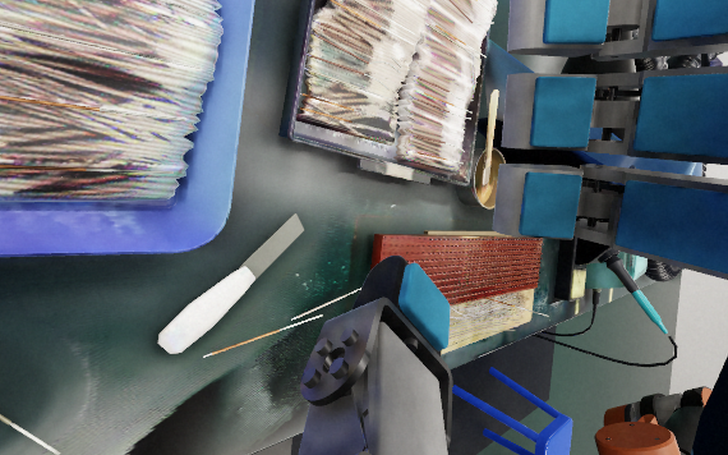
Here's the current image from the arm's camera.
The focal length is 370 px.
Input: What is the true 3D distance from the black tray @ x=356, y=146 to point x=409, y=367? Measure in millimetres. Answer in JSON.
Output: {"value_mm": 245}
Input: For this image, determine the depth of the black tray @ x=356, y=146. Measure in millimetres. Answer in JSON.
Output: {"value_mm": 314}
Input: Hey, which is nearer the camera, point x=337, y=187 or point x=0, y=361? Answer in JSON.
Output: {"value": "point x=0, y=361"}
